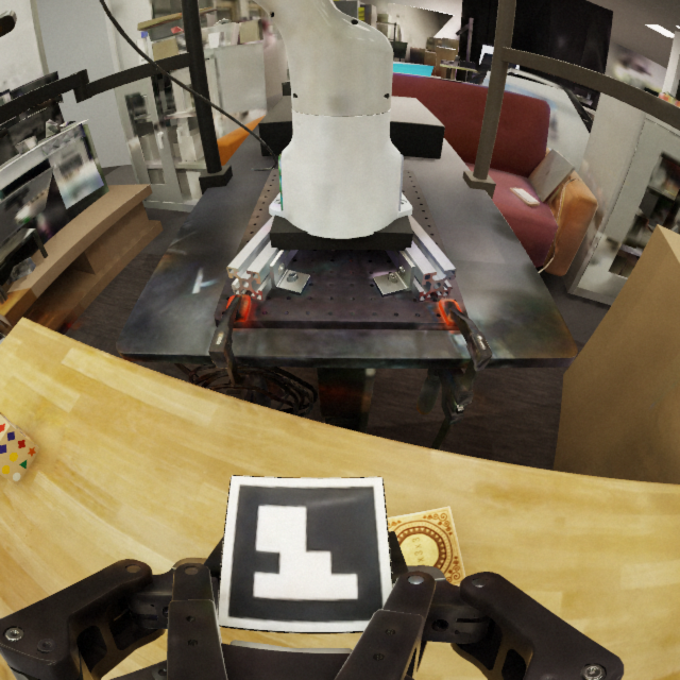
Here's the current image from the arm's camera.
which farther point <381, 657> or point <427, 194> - Point <427, 194>.
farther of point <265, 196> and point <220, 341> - Point <265, 196>.
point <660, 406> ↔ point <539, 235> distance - 98.0cm.
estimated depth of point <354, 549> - 9.9cm.
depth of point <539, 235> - 127.8cm.
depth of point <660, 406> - 51.2cm.
